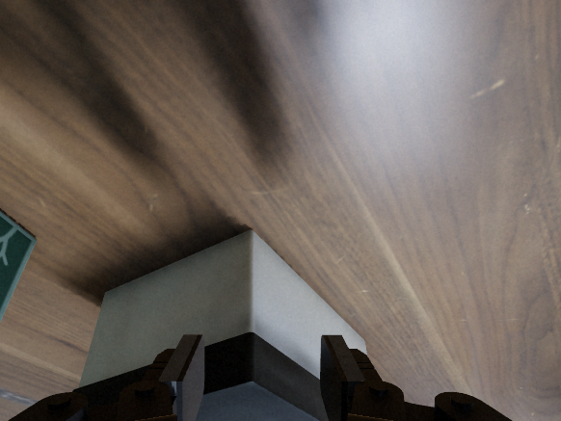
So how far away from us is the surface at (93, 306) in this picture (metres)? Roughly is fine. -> I'd estimate 0.28 m.
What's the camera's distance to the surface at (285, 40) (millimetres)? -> Estimated at 152 mm.
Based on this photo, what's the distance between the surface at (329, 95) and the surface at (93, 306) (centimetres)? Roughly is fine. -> The distance is about 21 cm.
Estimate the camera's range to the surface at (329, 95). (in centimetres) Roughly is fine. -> I'd say 17 cm.
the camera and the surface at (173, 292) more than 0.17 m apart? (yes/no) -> Yes.
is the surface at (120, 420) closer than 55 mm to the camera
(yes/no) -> No.
